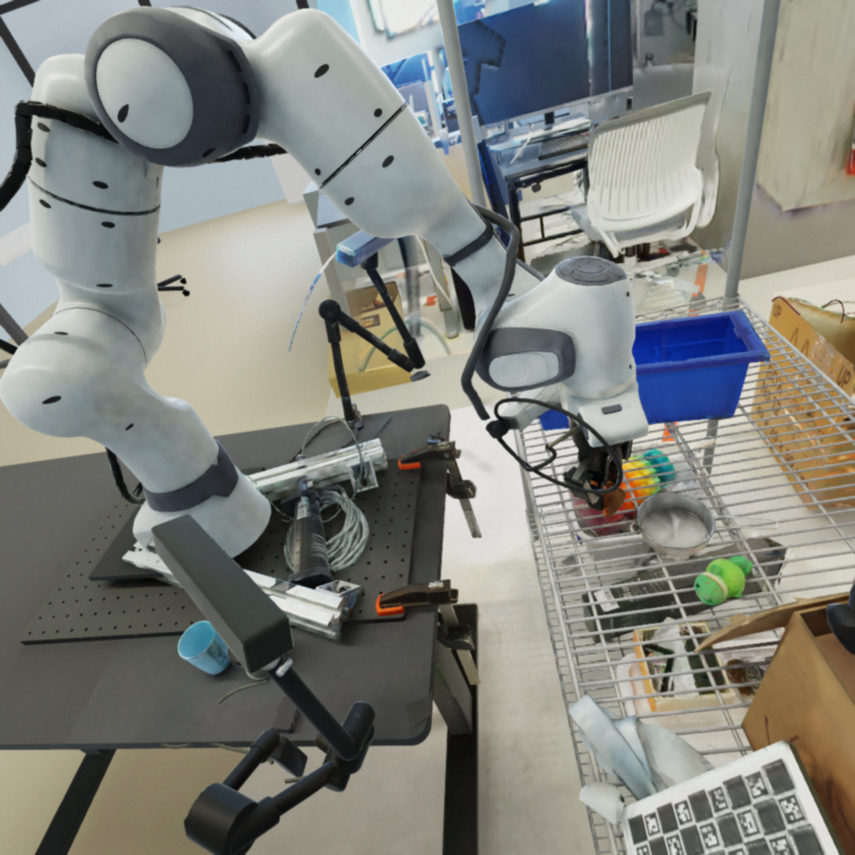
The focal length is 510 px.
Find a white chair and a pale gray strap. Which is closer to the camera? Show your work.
White chair: pixel (629, 145), depth ≈ 193.8 cm
Pale gray strap: pixel (638, 751), depth ≈ 52.4 cm
Comparison: 52.4 < 193.8
Answer: pale gray strap
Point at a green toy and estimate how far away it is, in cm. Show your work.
Location: (731, 579)
Edge pixels: (694, 588), (750, 571)
Size in the image = √((750 - 694)² + (588 - 571)²) = 59 px
True size ≈ 7.4 cm
Depth = focal length × true size / size in the image = 510 × 7.4 / 59 = 64.0 cm
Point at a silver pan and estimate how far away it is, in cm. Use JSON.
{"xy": [675, 531], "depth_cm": 72.2}
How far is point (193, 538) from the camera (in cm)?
41.9
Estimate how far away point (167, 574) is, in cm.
76.8
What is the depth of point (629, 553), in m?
1.323
